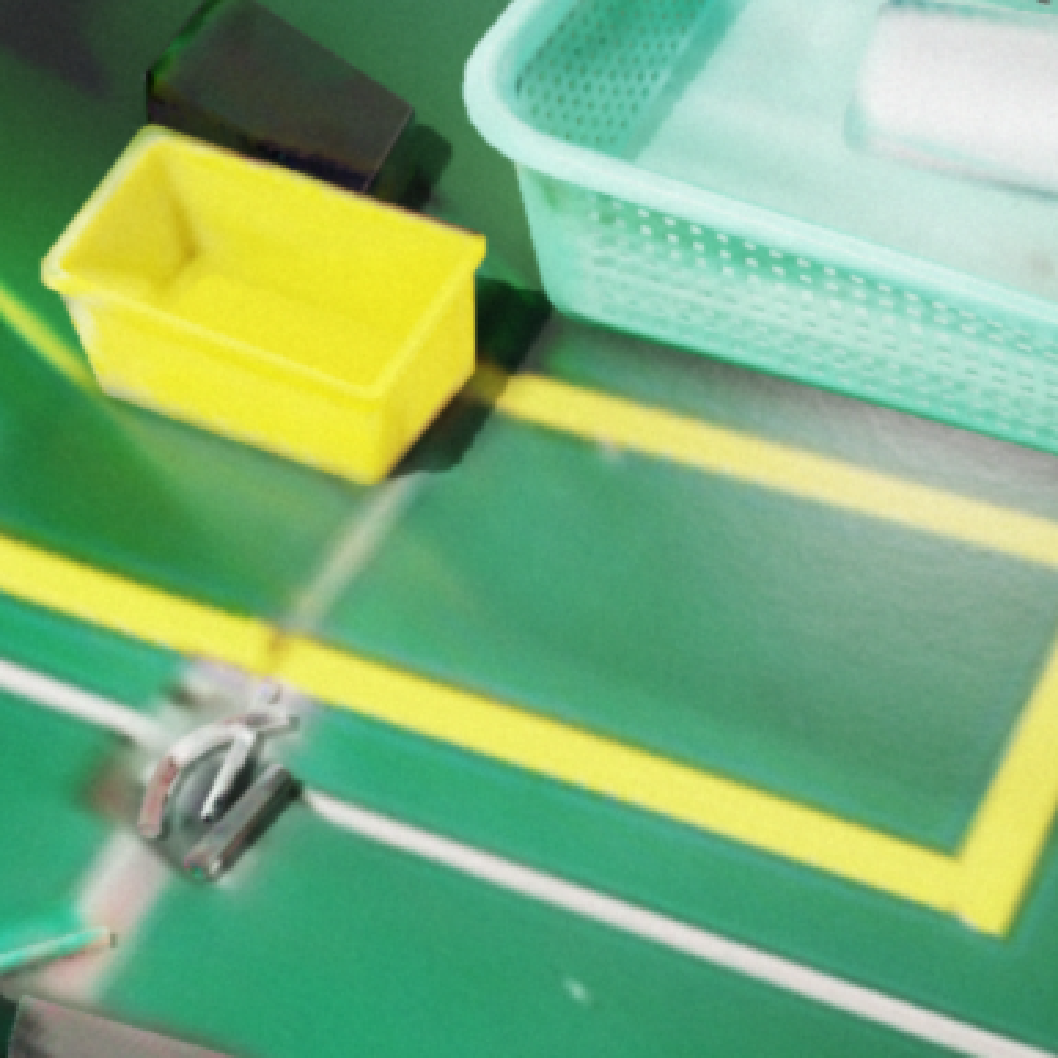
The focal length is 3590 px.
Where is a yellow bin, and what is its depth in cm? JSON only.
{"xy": [314, 303], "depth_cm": 139.2}
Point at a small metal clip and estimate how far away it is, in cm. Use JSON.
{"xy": [158, 795], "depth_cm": 120.3}
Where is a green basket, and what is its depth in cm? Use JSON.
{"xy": [1045, 336], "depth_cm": 123.3}
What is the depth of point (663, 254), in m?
1.33
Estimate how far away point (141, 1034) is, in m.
1.12
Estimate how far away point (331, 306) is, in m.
1.39
